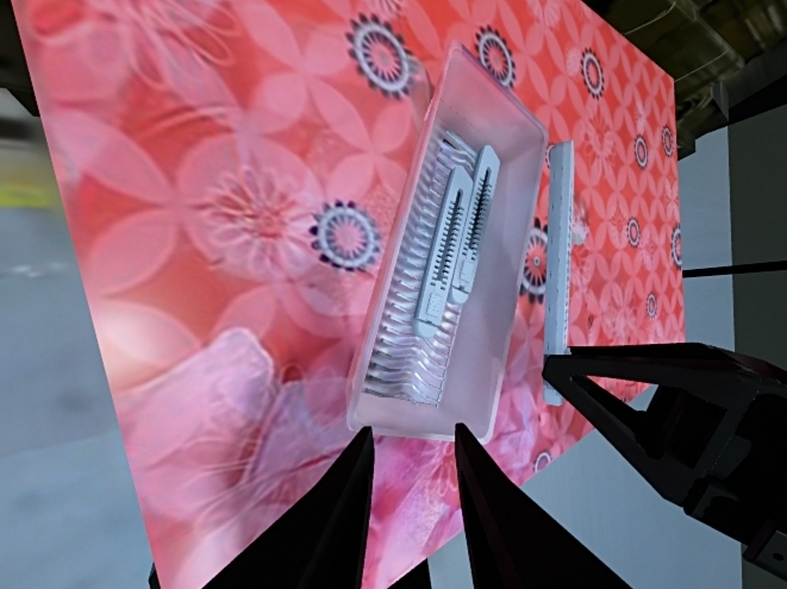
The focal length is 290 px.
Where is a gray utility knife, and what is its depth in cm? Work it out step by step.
Pixel: (561, 232)
Edges: (557, 354), (563, 141)
Apparent size = sqrt((563 - 557)**2 + (354 - 141)**2) = 213 px
Physical size ~ 11.7 cm
Distance from the camera = focal length * physical size / apparent size = 290 * 11.7 / 213 = 15.9 cm
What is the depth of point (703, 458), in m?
0.12
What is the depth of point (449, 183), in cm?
24.9
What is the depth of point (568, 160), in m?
0.16
